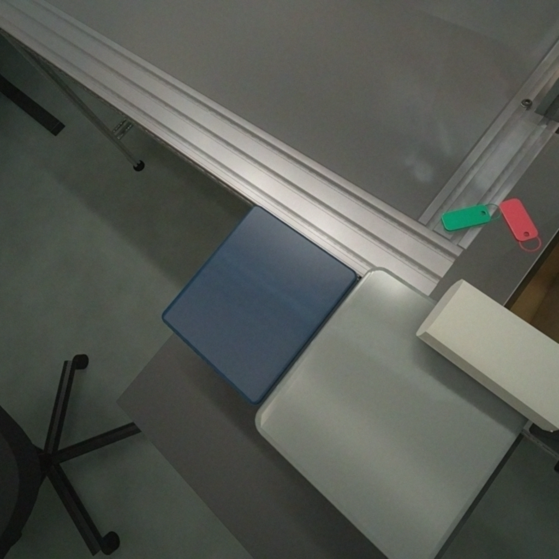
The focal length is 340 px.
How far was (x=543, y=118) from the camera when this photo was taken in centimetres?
39.6

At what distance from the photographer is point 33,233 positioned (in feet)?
4.85

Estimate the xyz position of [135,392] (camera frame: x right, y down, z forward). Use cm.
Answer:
(-18.6, 14.6, 43.3)

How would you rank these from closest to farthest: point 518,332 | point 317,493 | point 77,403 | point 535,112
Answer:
point 518,332 < point 317,493 < point 535,112 < point 77,403

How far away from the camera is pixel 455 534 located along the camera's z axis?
1.096ft

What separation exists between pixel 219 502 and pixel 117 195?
1.39 meters

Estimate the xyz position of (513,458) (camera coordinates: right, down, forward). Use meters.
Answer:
(0.660, 0.503, 0.947)

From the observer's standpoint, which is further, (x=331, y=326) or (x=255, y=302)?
(x=255, y=302)

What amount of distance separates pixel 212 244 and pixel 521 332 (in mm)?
1188

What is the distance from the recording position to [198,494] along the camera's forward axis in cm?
38.7

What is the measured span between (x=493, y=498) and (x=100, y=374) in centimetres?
131.4

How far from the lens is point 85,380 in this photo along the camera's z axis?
4.090ft

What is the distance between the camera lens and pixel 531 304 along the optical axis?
0.64m

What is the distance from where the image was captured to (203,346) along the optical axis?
1.040ft

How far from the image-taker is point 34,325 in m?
1.35

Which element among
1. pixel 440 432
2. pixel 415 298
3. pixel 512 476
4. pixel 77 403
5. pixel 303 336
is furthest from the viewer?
pixel 77 403

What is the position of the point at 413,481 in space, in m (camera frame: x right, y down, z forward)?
(0.087, 0.131, 0.219)

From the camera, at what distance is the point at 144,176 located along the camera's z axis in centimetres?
145.3

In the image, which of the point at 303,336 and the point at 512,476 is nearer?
the point at 303,336

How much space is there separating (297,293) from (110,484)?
1208mm

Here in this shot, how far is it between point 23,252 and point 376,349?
5.597 feet

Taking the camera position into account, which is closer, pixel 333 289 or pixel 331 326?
pixel 331 326

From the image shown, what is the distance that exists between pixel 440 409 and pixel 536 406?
5.4cm
